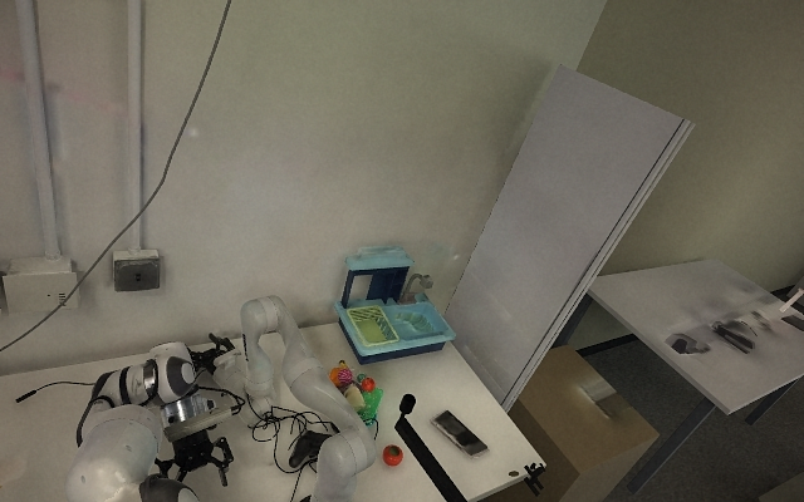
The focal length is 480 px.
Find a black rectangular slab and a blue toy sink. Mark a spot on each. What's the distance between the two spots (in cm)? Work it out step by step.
Black rectangular slab: at (444, 419), depth ≈ 154.6 cm
Blue toy sink: at (387, 270), depth ≈ 171.8 cm
Offset across the image ≈ 50.8 cm
Depth offset = 171.8 - 154.6 = 17.2 cm
Distance = √(offset across the image² + depth offset²) = √(50.8² + 17.2²) = 53.6 cm
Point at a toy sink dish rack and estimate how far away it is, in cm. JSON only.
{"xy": [373, 328], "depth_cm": 176.4}
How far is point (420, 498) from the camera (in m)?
1.319
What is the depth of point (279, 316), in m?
1.227
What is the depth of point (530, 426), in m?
2.004
